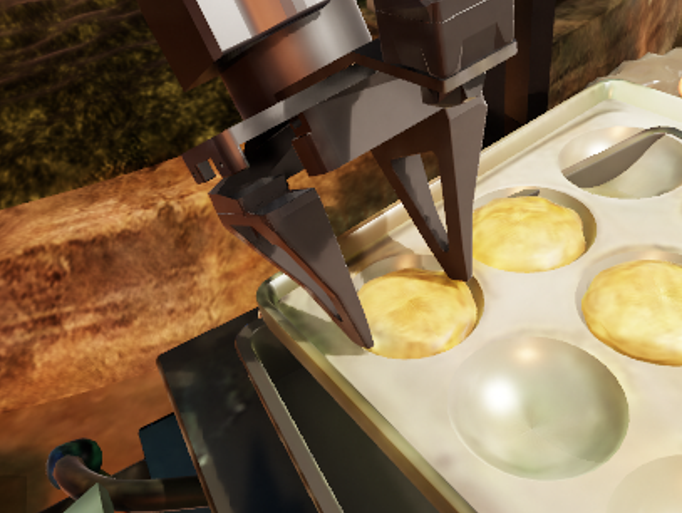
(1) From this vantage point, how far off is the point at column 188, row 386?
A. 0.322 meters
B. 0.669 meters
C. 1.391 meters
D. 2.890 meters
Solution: A. 0.322 meters
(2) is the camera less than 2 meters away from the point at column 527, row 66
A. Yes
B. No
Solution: A. Yes
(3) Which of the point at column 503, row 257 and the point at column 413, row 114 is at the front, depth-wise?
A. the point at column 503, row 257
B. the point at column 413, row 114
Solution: B. the point at column 413, row 114
